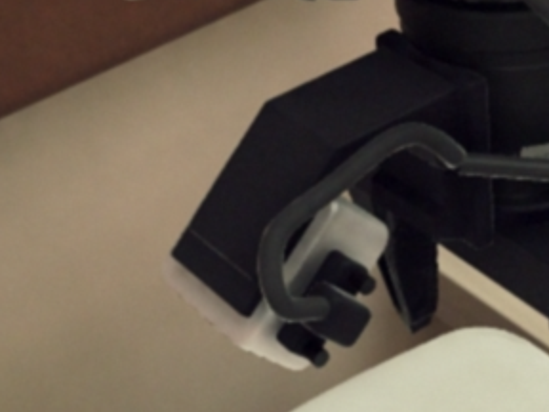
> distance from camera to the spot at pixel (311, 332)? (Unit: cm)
33.4 centimetres
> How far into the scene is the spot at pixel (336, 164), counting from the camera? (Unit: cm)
33.5 centimetres
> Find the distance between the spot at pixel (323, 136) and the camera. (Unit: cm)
33.7 centimetres
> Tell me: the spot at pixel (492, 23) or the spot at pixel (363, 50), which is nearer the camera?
the spot at pixel (492, 23)
